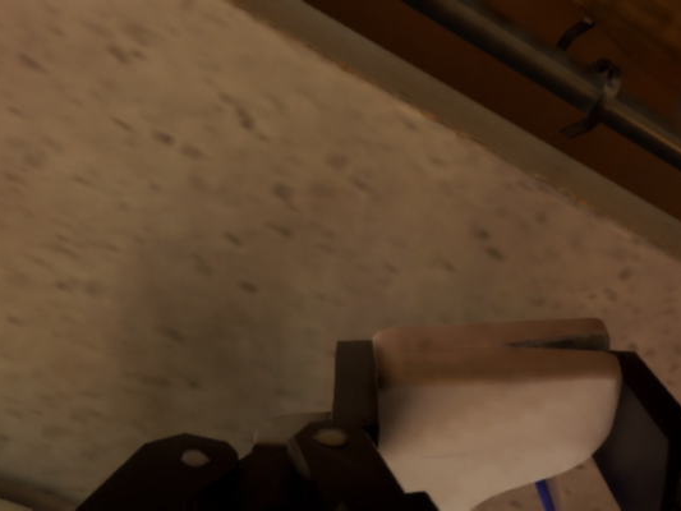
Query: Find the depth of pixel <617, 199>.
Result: The depth of pixel <617, 199> is 9.1 in.
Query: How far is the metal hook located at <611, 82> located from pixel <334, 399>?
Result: The 3D distance between the metal hook located at <611, 82> and pixel <334, 399> comes to 6.9 in.
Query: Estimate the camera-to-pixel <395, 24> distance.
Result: Seen from the camera, pixel <395, 24> lies at a depth of 13.7 in.
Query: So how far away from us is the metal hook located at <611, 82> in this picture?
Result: Looking through the camera, the metal hook located at <611, 82> is about 10.7 in away.
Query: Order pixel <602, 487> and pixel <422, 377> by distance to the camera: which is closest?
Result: Of pixel <602, 487> and pixel <422, 377>, the shallower in depth is pixel <422, 377>.
